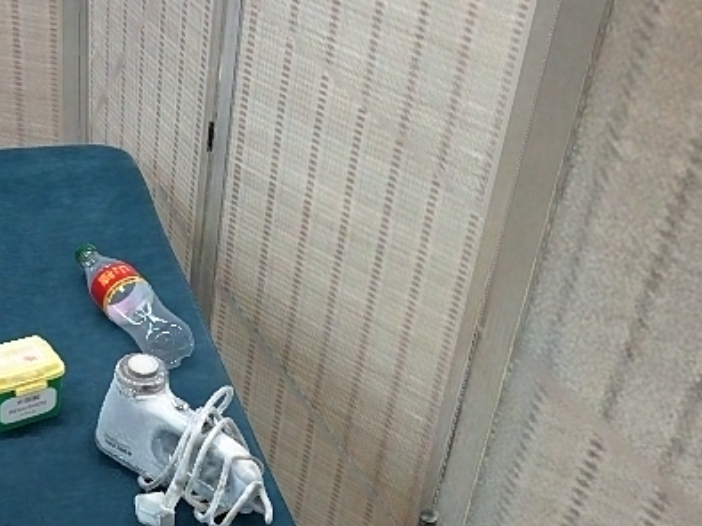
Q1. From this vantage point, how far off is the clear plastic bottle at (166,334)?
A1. 1.32 metres

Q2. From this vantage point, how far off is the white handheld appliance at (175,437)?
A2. 1.19 metres

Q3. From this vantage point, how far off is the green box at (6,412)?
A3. 1.21 metres

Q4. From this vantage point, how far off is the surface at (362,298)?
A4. 1.59 metres

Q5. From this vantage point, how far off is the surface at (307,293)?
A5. 1.65 metres

